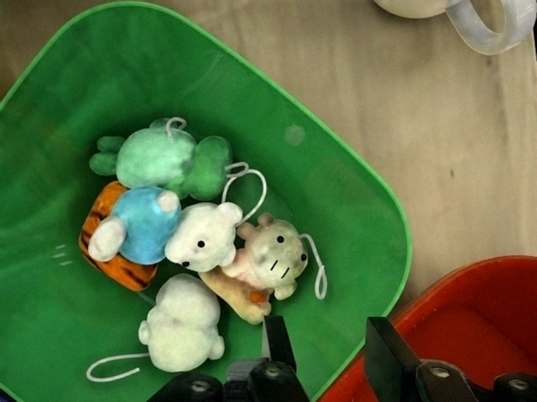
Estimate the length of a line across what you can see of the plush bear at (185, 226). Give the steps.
Physical size ≈ 8.3 cm
Opposite edges: (89, 242), (249, 217)
Size in the image = √((249 - 89)² + (242 - 217)²) = 162 px
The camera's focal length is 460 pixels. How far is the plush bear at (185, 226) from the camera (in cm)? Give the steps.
Depth = focal length × physical size / size in the image = 460 × 8.3 / 162 = 23.6 cm
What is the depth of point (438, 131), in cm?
27.8
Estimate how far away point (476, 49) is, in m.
0.233
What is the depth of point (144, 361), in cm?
27.4
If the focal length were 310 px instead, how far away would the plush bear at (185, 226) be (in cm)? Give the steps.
Depth = focal length × physical size / size in the image = 310 × 8.3 / 162 = 15.9 cm
